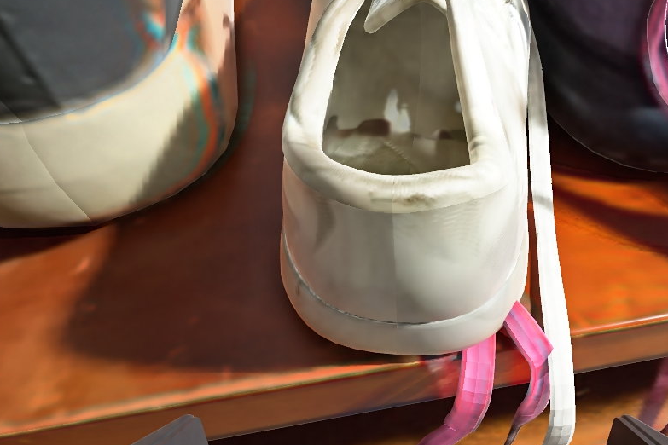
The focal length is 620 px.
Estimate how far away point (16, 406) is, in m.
0.150
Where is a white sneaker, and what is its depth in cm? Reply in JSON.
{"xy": [432, 157], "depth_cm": 17.8}
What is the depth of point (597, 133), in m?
0.197
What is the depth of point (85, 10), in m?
0.150
